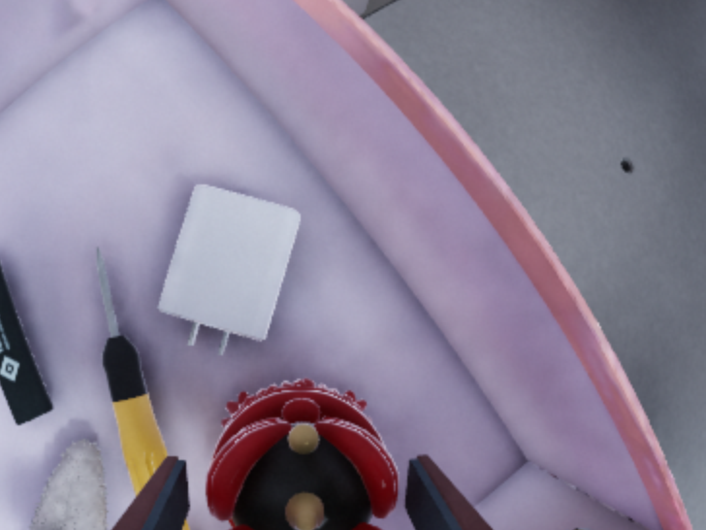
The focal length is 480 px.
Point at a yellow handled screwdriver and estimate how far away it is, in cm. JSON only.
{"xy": [130, 408], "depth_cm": 18.5}
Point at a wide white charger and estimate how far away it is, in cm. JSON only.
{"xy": [227, 286], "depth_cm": 17.5}
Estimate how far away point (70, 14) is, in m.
0.18
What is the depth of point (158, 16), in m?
0.20
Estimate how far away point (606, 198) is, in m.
0.26
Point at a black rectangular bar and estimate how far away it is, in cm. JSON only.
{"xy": [0, 305], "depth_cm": 18.9}
